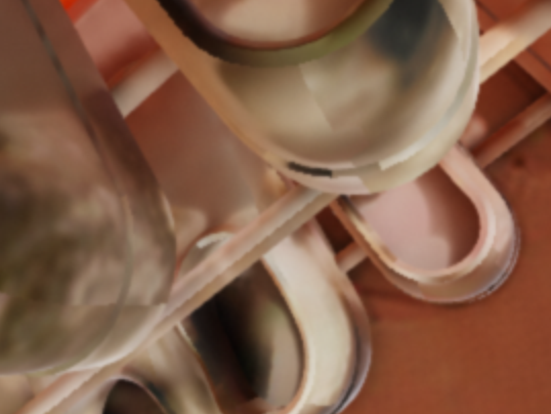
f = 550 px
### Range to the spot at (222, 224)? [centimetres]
28.8 cm.

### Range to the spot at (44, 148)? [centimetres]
14.9 cm.

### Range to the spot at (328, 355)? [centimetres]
27.5 cm.

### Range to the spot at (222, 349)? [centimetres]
30.8 cm.

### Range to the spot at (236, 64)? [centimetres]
10.8 cm.

